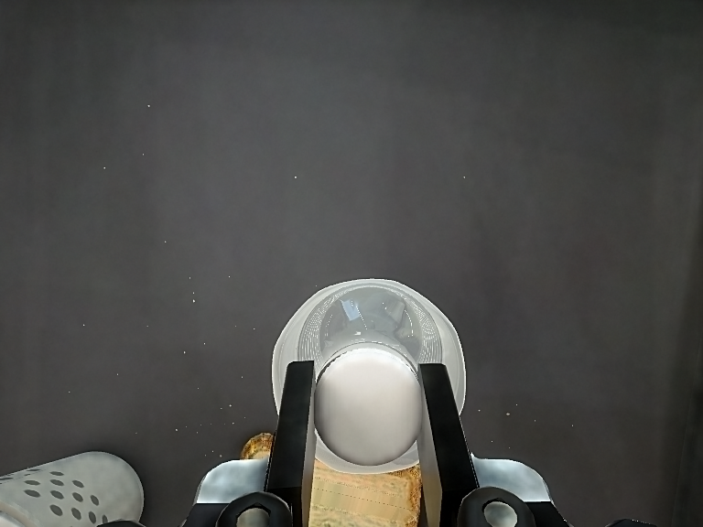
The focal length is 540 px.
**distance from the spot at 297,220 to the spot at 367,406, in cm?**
21.2 centimeters

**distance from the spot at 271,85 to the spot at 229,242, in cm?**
9.6 centimeters

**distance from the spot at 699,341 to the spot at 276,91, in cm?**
29.2 centimeters

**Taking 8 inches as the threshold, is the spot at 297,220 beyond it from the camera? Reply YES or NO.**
YES

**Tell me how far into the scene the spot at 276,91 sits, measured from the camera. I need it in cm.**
32.2 centimeters

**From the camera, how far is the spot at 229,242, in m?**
0.320 meters

